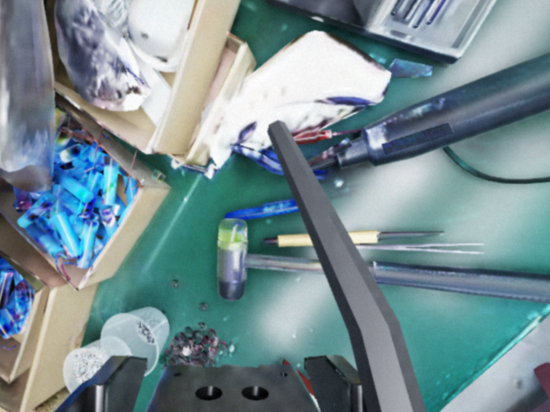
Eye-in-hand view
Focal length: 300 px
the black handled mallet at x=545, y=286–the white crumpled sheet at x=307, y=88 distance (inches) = 9.4
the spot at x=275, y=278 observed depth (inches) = 12.2
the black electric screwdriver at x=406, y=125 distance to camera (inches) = 9.9
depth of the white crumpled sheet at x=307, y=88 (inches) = 11.0
